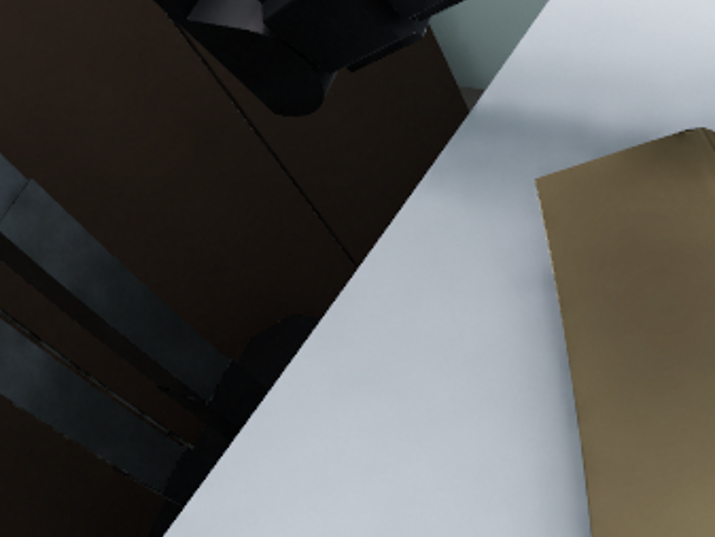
Q1. How far is point 94,370 from point 569,128?
Options: 0.86 m | 1.88 m
A1. 0.86 m

Q2. How much distance separates the camera from the tan box at 675,444?
Options: 0.10 m | 0.14 m | 0.32 m | 0.21 m
A2. 0.21 m

Q3. distance the tan box at 675,444 and point 136,94
Options: 1.96 m | 0.92 m | 0.20 m | 0.43 m
A3. 0.92 m

Q4. Can you tell me which is farther away, point 81,77 or point 677,385?
Options: point 81,77 | point 677,385
A4. point 81,77

Q5. point 569,128 vs point 94,370, which is further away
Options: point 569,128 | point 94,370
A5. point 94,370

Q6. Tell which is farther away: point 539,66 or point 359,353.
Options: point 359,353 | point 539,66
A6. point 539,66

Q7. Point 136,94 — depth?
Options: 0.43 m | 0.64 m | 0.96 m
A7. 0.96 m

Q8. Can you measure point 677,385 to point 81,77?
Options: 1.45 m | 0.89 m | 0.54 m
A8. 0.89 m

